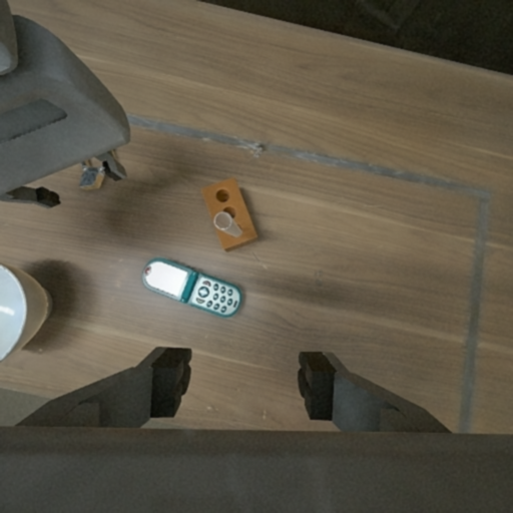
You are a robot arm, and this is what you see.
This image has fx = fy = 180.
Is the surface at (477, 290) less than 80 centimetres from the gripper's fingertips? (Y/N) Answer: Y
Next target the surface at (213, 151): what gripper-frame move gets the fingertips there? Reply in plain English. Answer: Looks like 6.1 centimetres to the left, 23.5 centimetres up and 23.2 centimetres forward.
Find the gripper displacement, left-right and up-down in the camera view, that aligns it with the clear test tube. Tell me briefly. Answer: Shift it 1.3 centimetres to the left and 7.8 centimetres up.
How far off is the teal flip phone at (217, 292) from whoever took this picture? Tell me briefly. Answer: That's 27.3 centimetres.
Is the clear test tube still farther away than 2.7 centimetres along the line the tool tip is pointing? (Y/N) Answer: Y
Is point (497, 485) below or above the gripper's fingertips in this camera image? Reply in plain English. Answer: In the camera image, point (497, 485) is below the gripper's fingertips.
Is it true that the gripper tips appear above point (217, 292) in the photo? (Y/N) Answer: N.
